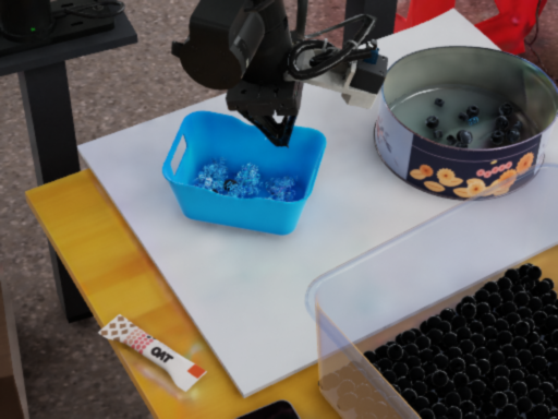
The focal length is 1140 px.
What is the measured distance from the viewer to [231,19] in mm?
935

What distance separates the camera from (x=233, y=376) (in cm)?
104.5

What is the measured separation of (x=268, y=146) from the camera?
3.943ft

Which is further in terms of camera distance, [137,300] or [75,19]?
[75,19]

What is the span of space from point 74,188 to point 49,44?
0.220m

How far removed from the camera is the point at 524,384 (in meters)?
1.021

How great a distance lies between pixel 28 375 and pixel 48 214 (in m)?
0.520

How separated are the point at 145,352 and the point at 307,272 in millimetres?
185

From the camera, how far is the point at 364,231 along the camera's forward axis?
46.29 inches

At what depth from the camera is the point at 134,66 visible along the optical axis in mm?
2150

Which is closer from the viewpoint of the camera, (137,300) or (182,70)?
(137,300)

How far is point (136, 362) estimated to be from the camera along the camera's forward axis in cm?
106.1

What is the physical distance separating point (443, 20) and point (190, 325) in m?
0.563

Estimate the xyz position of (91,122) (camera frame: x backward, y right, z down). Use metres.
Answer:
(-2.030, -0.335, -0.154)

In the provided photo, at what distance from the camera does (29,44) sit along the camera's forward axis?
1333 millimetres

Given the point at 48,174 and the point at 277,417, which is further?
the point at 48,174

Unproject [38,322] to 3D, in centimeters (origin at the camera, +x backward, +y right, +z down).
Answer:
(-170.9, -36.0, 16.9)
